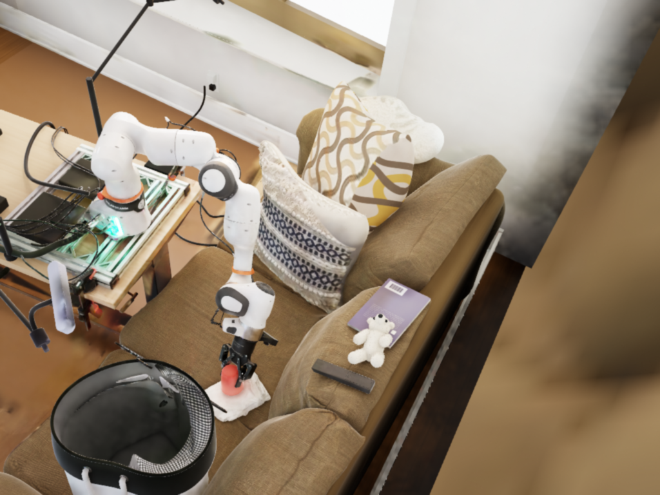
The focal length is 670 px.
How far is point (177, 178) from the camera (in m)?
2.52
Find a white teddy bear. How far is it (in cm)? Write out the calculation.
Position in the image: (373, 347)
Opposite edges: (364, 361), (382, 313)
Apparent size = sqrt((382 - 364)**2 + (361 - 313)**2) = 51 px
Physical size ~ 14.7 cm
Distance = focal length * physical size / apparent size = 670 * 14.7 / 51 = 193.1 cm
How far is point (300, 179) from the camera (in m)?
2.39
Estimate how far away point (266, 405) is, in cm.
225.6
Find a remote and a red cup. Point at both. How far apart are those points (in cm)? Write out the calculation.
Remote: pixel (333, 374), depth ~ 190.6 cm
Red cup: pixel (230, 372), depth ~ 219.4 cm
Difference in the image plane ~ 33.7 cm
Depth difference = 219.4 - 190.6 = 28.8 cm
Total distance = sqrt(difference in the image plane**2 + depth difference**2) = sqrt(33.7**2 + 28.8**2) = 44.3 cm
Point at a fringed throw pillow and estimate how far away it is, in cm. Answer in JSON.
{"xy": [294, 238], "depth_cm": 237.6}
